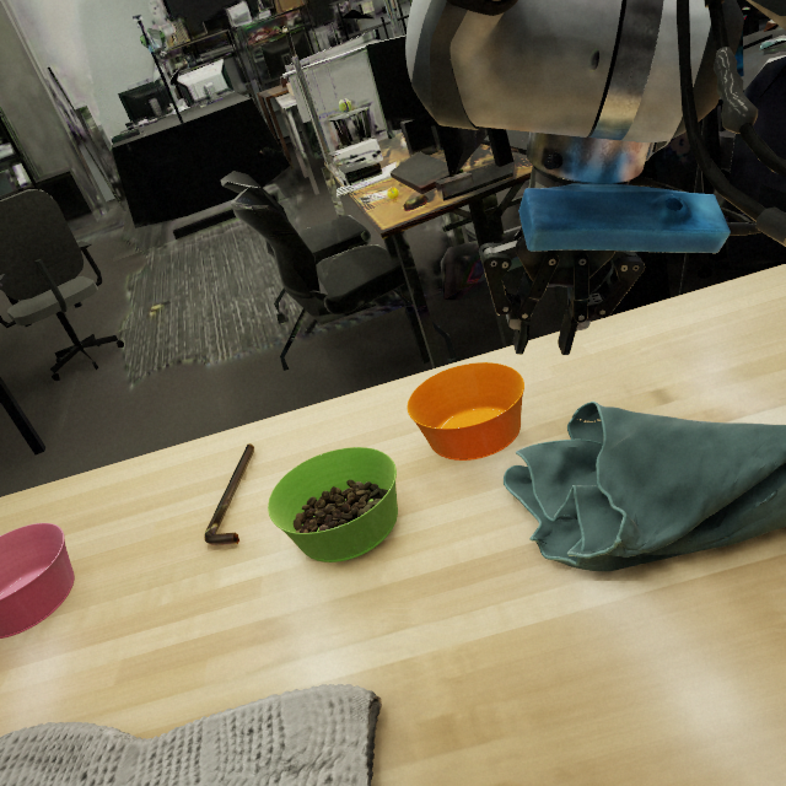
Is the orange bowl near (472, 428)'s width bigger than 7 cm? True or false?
True
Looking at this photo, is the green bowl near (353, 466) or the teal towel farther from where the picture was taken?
My answer is the green bowl.
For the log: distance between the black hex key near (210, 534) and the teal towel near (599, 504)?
The distance is about 36.8 cm.
